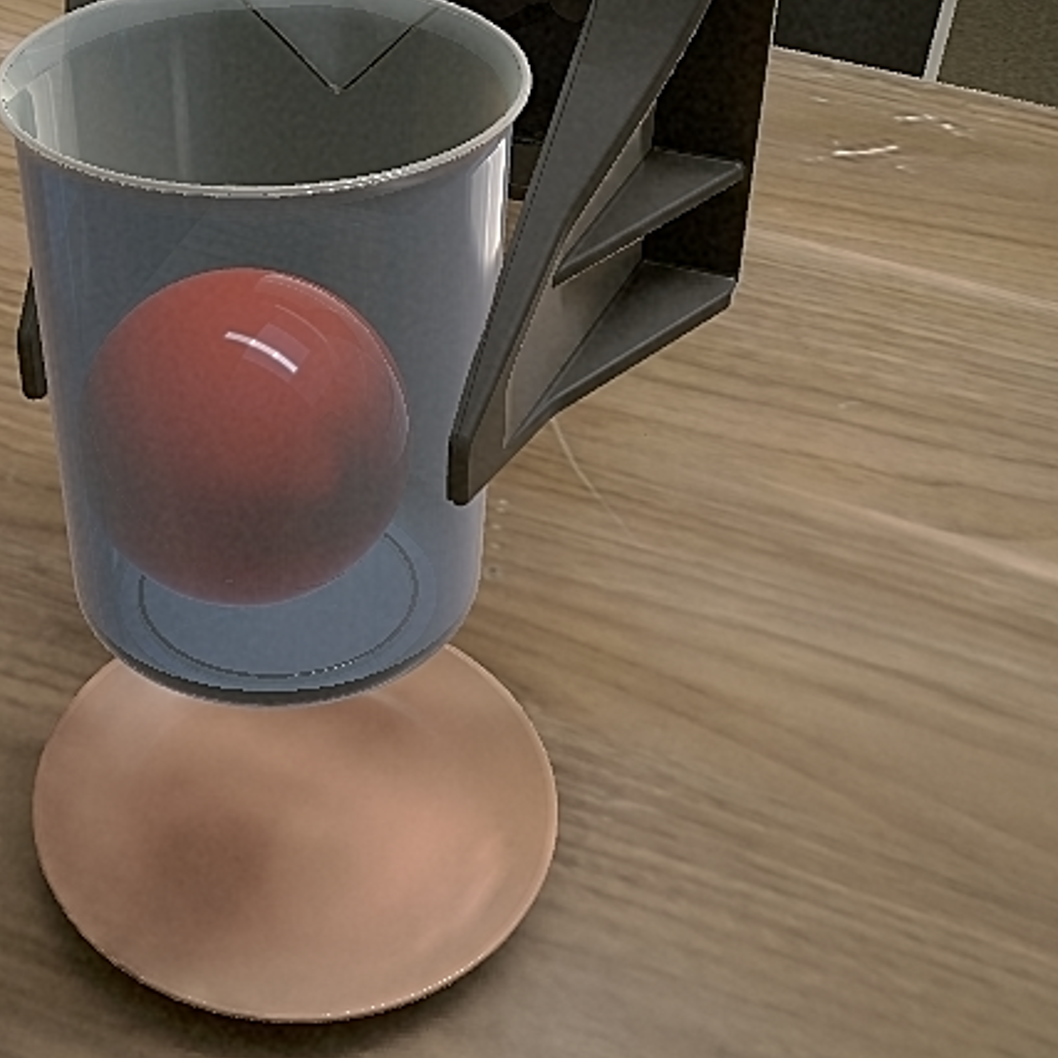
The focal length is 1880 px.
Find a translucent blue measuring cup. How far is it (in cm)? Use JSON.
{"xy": [199, 174], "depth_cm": 31.2}
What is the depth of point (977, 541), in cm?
43.7
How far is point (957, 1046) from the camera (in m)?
0.34
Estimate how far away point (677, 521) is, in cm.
44.0
